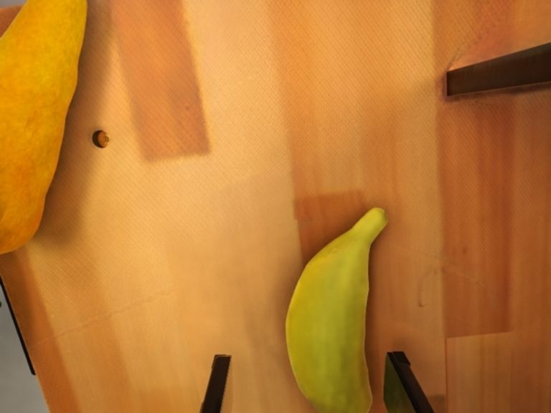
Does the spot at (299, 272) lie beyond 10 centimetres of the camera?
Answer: Yes.
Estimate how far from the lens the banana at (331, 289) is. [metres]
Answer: 0.130 metres.
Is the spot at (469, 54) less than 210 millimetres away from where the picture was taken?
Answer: Yes.
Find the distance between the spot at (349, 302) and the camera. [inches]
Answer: 5.2 inches.
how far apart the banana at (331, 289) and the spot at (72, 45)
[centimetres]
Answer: 12.6 centimetres.
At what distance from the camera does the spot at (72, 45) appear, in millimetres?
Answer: 119 millimetres.
